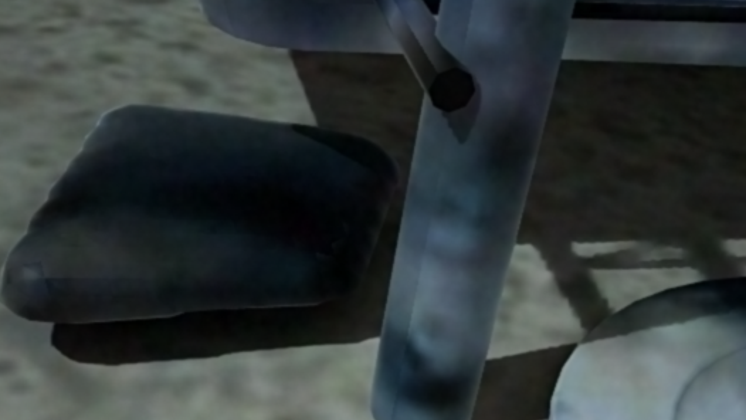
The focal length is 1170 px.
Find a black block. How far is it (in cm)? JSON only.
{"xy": [309, 190], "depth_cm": 15.5}
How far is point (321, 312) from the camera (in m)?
0.162
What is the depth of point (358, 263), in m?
0.155
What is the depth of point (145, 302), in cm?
14.2
